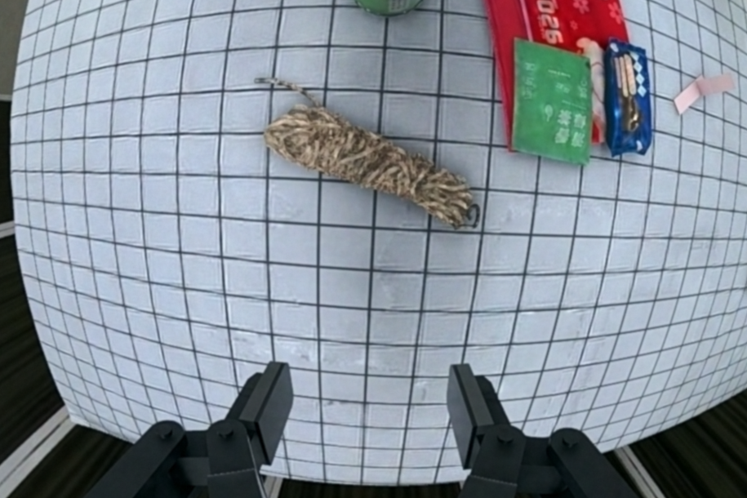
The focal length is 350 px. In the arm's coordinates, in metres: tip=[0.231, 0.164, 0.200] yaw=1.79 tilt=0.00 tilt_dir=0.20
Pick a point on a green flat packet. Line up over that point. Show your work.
Green flat packet: at (537, 115)
Where the gripper would land: (376, 256)
Gap right in the image ≈ 0.135 m
Gap up in the image ≈ 0.122 m
Image right, in the arm's axes = (cos(yaw), sin(yaw)) = (cos(1.79), sin(1.79)) = (-0.217, 0.976)
Image up, in the arm's axes = (-sin(yaw), cos(yaw)) = (-0.976, -0.217)
Move = gap right * image right + gap up * image up = 0.135 * (-0.217, 0.976) + 0.122 * (-0.976, -0.217) = (-0.148, 0.105) m
New position = tip + move = (0.231, 0.164) + (-0.148, 0.105) = (0.083, 0.269) m
Distance to move = sqrt((-0.148)^2 + 0.105^2) = 0.181 m
Lined up already (within 0.02 m)? 0.181 >= 0.02, so no
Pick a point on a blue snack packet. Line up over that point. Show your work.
Blue snack packet: at (630, 72)
Where the gripper would land: (376, 256)
Gap right in the image ≈ 0.226 m
Gap up in the image ≈ 0.169 m
Image right, in the arm's axes = (cos(yaw), sin(yaw)) = (cos(1.79), sin(1.79)) = (-0.217, 0.976)
Image up, in the arm's axes = (-sin(yaw), cos(yaw)) = (-0.976, -0.217)
Move = gap right * image right + gap up * image up = 0.226 * (-0.217, 0.976) + 0.169 * (-0.976, -0.217) = (-0.214, 0.184) m
New position = tip + move = (0.231, 0.164) + (-0.214, 0.184) = (0.017, 0.348) m
Distance to move = sqrt((-0.214)^2 + 0.184^2) = 0.282 m
Lined up already (within 0.02 m)? 0.282 >= 0.02, so no
